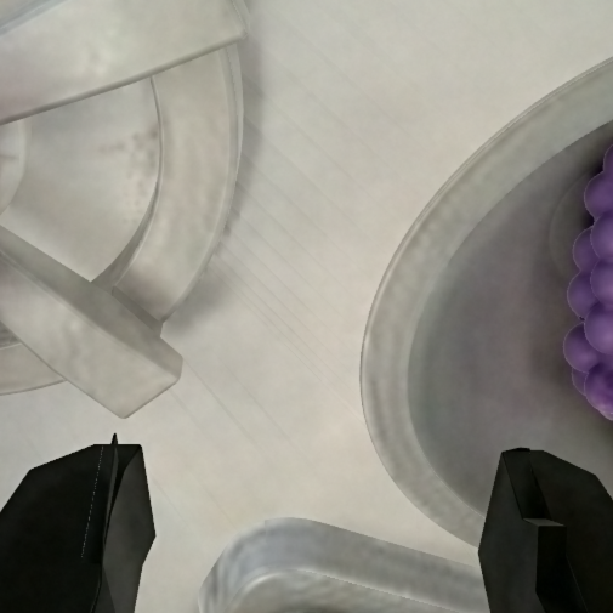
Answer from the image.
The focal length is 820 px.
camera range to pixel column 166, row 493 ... 215 mm
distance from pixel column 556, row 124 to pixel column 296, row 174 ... 49 mm
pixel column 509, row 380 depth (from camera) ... 245 mm
